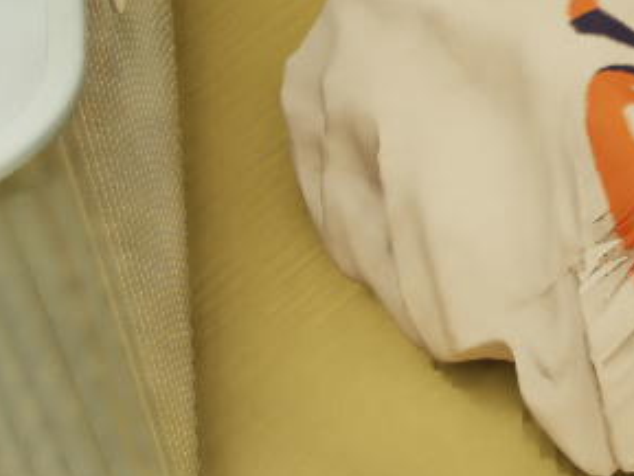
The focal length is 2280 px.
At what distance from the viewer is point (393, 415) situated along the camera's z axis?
1.691 ft

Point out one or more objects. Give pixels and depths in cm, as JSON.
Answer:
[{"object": "cream shirt", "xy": [597, 134], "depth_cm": 47.6}]

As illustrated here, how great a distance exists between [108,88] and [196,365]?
11.6cm

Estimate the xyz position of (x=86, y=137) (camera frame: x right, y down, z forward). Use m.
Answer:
(-0.040, -0.017, 0.394)

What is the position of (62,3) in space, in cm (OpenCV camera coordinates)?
(-4.2, -3.9, 37.9)

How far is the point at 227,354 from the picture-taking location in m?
0.534

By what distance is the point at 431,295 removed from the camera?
0.510m

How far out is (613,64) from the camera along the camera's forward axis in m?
0.490

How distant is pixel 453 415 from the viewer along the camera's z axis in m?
0.513

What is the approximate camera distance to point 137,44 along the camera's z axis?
49.5 cm

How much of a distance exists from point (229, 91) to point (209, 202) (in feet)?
0.124

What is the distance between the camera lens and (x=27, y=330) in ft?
1.299

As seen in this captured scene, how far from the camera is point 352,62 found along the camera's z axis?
1.761 feet
